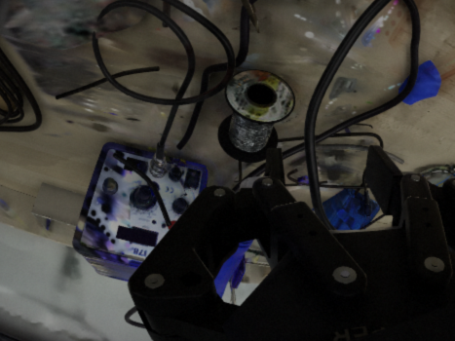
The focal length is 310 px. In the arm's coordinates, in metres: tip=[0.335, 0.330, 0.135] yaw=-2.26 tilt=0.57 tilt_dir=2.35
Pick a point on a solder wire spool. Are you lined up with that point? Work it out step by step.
Solder wire spool: at (252, 133)
Where the gripper would land: (319, 94)
Gap right in the image ≈ -0.045 m
Gap up in the image ≈ -0.046 m
Image right, in the arm's axes = (cos(yaw), sin(yaw)) = (cos(-2.26), sin(-2.26)) = (-0.636, -0.772)
Image up, in the arm's axes = (-sin(yaw), cos(yaw)) = (0.772, -0.636)
Move = gap right × image right + gap up × image up = -0.045 × (-0.636, -0.772) + (-0.046) × (0.772, -0.636) = (-0.007, 0.064) m
Target = tip + move = (0.335, 0.330) + (-0.007, 0.064) = (0.328, 0.394) m
Length of the move = √((-0.007)² + 0.064²) = 0.064 m
Lined up (within 0.02 m)? 0.064 ≥ 0.02, so no
